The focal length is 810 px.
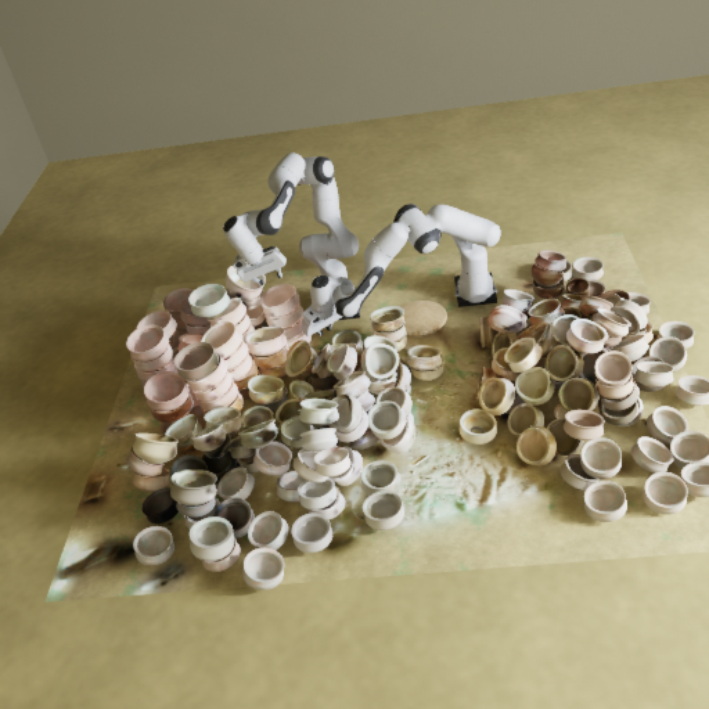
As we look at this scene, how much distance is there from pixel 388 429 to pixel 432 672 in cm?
83.8

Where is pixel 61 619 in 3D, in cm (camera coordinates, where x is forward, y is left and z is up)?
(261.0, 94.7, -85.7)

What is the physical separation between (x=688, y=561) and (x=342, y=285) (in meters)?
1.60

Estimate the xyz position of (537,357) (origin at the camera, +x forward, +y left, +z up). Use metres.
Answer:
(2.892, -0.657, -0.012)

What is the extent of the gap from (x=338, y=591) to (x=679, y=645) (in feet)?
3.28

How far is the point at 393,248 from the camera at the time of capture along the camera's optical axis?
10.230 feet

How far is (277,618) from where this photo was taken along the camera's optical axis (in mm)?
2499

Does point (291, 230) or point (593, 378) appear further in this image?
point (291, 230)

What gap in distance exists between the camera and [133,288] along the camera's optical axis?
4.09 metres

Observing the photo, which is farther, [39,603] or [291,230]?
[291,230]

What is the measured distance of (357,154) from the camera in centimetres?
489.2

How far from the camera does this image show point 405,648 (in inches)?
92.86

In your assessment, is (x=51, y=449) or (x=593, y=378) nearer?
(x=593, y=378)

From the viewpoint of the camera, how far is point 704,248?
365.1 cm

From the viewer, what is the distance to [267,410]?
3.14 m

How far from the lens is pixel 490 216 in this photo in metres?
4.12

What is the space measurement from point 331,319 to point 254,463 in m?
0.81

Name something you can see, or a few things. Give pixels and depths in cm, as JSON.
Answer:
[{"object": "clay pot", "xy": [612, 363], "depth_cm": 278.4}, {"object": "small beige pot", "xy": [423, 353], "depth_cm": 325.4}]
